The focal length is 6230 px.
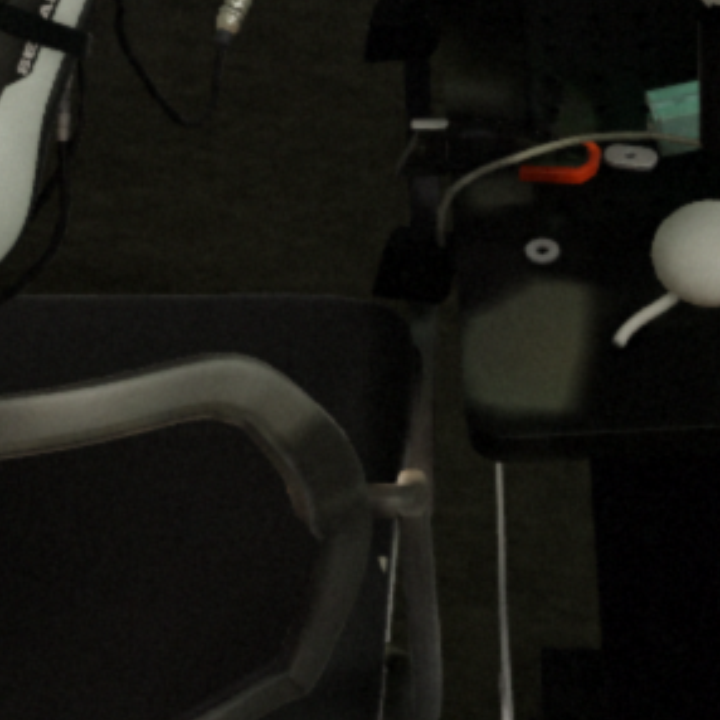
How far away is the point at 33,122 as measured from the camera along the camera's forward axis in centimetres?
282.7

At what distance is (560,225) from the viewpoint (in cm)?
322.4

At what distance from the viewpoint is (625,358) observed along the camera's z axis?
3.159 metres

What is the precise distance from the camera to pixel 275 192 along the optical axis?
14.903 feet

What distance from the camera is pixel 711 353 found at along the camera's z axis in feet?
10.365

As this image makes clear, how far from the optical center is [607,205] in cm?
323.1

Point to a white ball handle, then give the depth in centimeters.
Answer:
[691,240], 316.2 centimeters

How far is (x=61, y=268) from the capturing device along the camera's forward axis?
448.8 cm

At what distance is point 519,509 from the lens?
14.059ft

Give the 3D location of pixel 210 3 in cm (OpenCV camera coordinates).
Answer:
(-11.3, -26.9, 470.7)

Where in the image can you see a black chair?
[76,691]
